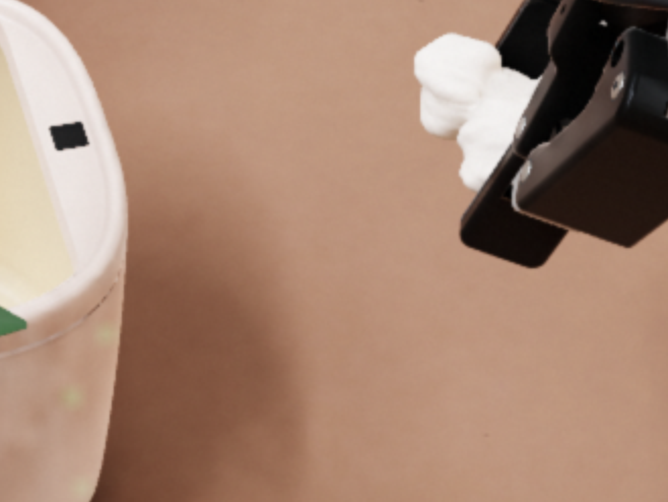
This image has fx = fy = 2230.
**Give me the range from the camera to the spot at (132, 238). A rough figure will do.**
76 centimetres

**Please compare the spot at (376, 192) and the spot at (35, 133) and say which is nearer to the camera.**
The spot at (35, 133)

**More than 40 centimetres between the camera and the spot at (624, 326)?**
Yes

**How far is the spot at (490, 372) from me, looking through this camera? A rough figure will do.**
74 centimetres

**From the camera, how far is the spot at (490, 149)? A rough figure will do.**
52 centimetres

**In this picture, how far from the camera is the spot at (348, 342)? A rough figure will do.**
74 centimetres

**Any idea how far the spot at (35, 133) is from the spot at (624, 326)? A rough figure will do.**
24 centimetres

